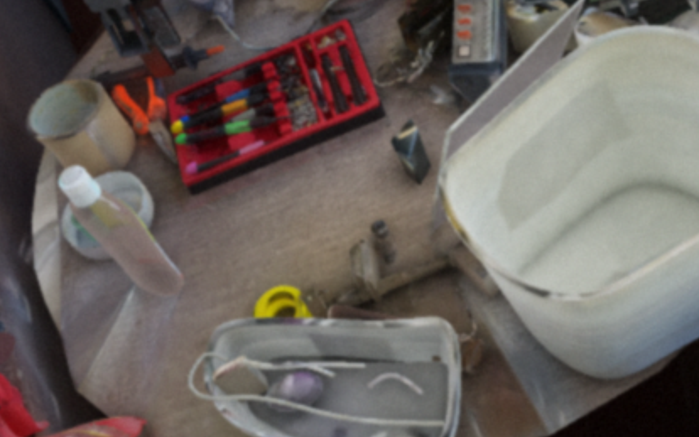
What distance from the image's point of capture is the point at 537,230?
0.823 meters

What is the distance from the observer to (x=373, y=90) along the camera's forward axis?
98.5 centimetres

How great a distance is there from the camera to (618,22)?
0.912m

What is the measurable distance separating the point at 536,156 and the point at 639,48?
108 millimetres

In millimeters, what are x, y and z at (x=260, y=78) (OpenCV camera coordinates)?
(-95, -150, 1069)

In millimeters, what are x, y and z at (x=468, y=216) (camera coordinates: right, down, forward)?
(89, -1, 755)

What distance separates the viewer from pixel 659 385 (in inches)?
59.83

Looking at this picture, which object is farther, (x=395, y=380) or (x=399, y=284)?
(x=399, y=284)

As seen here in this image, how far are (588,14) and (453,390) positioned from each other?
1.325ft

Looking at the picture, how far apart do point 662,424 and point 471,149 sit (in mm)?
909

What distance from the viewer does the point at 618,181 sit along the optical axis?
84.4 centimetres

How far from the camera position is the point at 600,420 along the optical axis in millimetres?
1515

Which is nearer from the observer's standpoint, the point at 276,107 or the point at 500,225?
the point at 500,225

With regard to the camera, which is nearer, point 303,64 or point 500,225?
point 500,225

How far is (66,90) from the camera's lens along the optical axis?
3.466 ft

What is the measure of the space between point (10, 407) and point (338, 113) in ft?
1.352

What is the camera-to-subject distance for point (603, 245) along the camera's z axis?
82.4 centimetres
